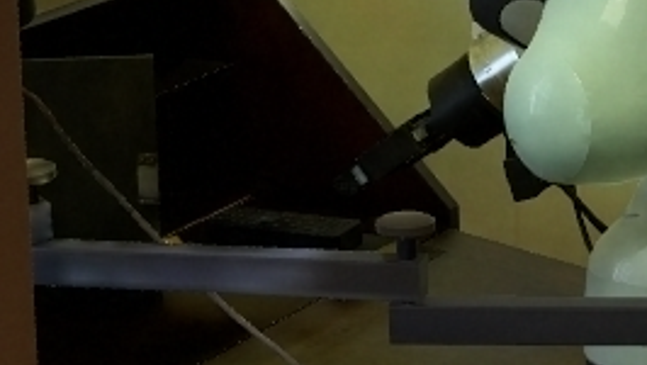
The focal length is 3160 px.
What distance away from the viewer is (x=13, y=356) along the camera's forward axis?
139.8cm

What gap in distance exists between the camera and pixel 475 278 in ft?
9.577

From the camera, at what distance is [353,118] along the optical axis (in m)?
3.069

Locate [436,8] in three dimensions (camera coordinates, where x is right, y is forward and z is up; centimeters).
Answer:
(12.6, 351.5, 19.4)

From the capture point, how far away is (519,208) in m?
3.523

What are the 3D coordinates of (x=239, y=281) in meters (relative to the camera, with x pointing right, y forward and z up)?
(-0.049, 1.833, -0.057)

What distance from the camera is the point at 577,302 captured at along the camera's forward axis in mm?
1800

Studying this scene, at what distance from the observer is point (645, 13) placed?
2.146 m

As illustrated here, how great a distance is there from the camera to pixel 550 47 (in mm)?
2144

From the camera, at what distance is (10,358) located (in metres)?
1.396

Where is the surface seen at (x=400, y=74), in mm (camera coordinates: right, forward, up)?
(86, 3561, 122)

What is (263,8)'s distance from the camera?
3090 millimetres
